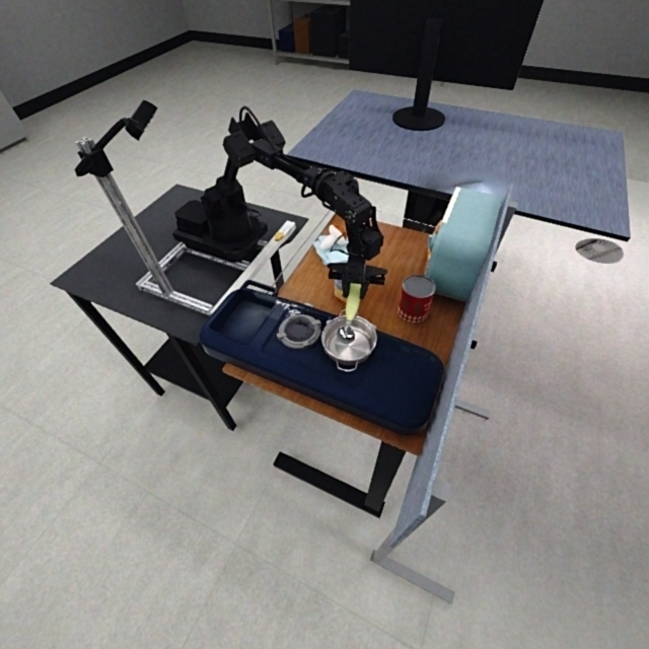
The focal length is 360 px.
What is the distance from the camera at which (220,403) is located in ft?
3.927

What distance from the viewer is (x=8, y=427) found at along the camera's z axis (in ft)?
4.599

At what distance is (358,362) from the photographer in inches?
25.18

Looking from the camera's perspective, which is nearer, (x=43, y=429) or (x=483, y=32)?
(x=483, y=32)

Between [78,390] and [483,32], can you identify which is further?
[78,390]

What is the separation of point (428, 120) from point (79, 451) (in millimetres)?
1813

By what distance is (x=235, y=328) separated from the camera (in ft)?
2.510

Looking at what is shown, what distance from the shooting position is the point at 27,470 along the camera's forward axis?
1.298m

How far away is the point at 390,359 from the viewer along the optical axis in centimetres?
66.5

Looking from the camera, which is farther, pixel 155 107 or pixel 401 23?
pixel 401 23

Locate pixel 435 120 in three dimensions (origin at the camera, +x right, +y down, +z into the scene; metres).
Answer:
(0.421, -0.775, 1.348)

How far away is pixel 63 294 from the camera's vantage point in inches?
72.41

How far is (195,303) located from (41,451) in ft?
3.394

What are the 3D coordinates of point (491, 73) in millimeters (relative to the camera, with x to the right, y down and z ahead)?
(557, -837, 1187)

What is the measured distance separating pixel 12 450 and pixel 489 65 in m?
2.184

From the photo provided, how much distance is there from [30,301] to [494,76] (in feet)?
7.461

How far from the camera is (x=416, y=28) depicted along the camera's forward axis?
3.888ft
